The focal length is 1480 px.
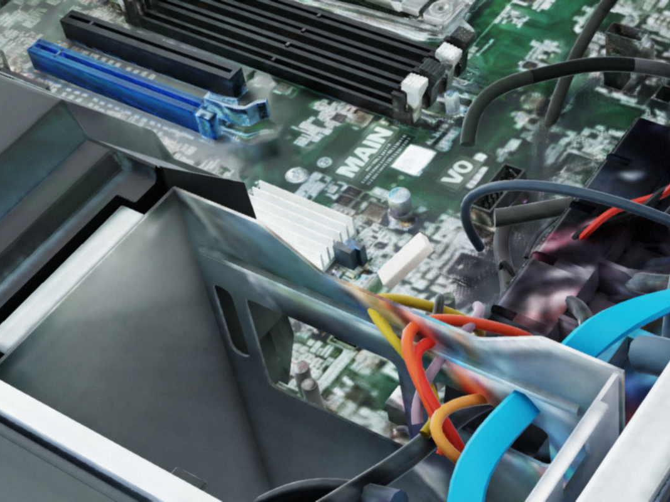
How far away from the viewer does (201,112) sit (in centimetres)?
54.5

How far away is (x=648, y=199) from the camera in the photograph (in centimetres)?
37.9

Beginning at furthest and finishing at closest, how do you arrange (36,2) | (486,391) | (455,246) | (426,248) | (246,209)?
(36,2) → (455,246) → (246,209) → (426,248) → (486,391)

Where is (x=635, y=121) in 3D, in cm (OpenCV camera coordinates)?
(8.4, -3.6, 41.1)

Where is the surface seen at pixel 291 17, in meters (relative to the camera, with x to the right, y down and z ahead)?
(-0.017, -0.093, 0.591)

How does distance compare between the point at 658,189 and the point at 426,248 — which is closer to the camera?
the point at 426,248

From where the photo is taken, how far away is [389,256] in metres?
0.49

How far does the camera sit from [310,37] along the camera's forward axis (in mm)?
575

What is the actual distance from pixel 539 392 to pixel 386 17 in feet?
1.00

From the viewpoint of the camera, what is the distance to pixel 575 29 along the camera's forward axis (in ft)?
1.85

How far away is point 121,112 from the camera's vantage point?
56.9 cm

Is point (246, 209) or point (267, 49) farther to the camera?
point (267, 49)

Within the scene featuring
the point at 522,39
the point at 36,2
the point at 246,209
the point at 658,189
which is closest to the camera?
the point at 246,209

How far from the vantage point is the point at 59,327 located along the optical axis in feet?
1.04

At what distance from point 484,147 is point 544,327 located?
0.17 m

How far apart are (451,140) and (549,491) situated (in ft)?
0.92

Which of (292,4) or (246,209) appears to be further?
(292,4)

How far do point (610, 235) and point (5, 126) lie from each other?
155 millimetres

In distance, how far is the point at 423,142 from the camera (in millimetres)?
532

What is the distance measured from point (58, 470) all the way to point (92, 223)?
0.08 meters

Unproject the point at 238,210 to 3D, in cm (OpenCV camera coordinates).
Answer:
(-2.4, -1.0, 36.4)

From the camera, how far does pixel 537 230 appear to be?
493 mm

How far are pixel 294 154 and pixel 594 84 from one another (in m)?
0.11
